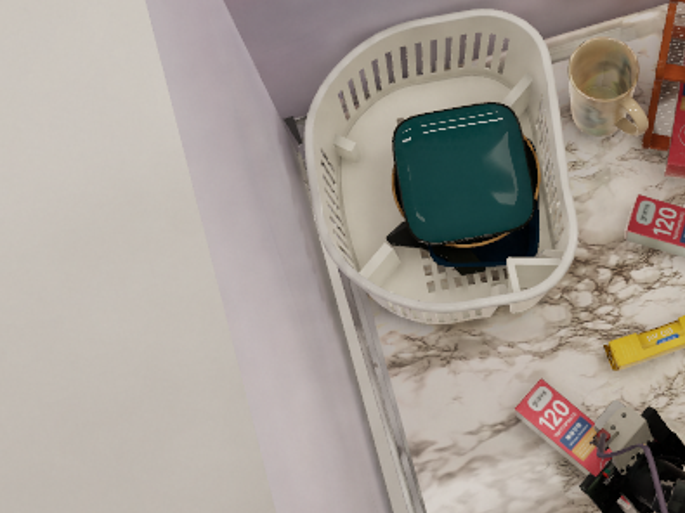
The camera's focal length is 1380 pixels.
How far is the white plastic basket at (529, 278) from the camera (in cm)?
186.7
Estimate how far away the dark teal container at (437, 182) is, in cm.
192.6
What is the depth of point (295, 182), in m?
1.91
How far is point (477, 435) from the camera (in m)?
1.84
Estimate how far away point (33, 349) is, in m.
2.69
